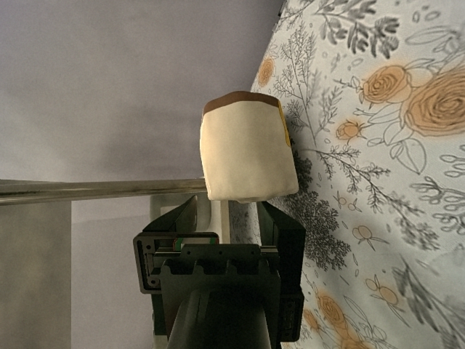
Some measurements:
Is pixel <188, 190> within 4 cm of the gripper's line of approach? (Y/N)
Answer:
N
Move the jaws to point at pixel <320, 16>: how far each way? Round it.
Answer:
10 cm right / 21 cm up
How far would my fingertips travel in a straight line to get to pixel <188, 190>? Round it.
Answer:
9 cm
How far must I push the gripper forward so the fingertips line up with pixel <320, 16>? Round it.
Answer:
2 cm
